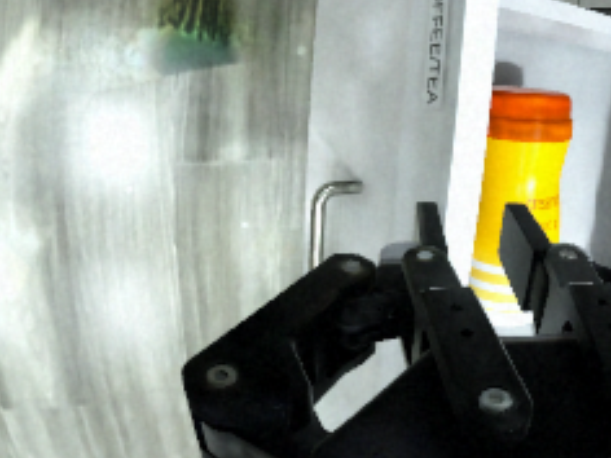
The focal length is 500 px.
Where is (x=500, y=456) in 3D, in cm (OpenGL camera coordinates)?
(2.9, -3.7, -6.8)

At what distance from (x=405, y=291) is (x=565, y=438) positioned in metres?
0.058

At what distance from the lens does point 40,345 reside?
964 millimetres

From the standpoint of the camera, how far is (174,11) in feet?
2.814

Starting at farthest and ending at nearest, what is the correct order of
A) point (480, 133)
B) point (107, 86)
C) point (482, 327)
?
point (107, 86), point (480, 133), point (482, 327)

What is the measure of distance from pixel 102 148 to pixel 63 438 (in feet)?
2.312

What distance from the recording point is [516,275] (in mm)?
144

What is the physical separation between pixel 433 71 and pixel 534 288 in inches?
4.59

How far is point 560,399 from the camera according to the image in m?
0.077

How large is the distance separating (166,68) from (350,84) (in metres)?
0.711

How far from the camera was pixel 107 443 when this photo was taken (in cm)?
109.9

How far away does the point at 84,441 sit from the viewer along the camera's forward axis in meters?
1.073

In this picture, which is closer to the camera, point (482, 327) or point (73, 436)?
point (482, 327)

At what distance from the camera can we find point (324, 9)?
0.303 metres

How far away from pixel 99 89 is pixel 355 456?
36.31 inches

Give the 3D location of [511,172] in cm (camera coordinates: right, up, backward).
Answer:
(13.4, 3.5, -30.4)

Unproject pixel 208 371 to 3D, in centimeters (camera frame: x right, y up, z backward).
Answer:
(-1.8, -2.6, -8.7)

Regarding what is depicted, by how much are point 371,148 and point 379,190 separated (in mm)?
23

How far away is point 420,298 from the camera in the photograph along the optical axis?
10.3 cm

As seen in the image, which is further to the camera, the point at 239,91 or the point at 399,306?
the point at 239,91

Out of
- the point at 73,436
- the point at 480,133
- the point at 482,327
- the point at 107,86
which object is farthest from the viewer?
the point at 73,436

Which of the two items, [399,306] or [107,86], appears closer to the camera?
[399,306]

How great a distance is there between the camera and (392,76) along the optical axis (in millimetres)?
238
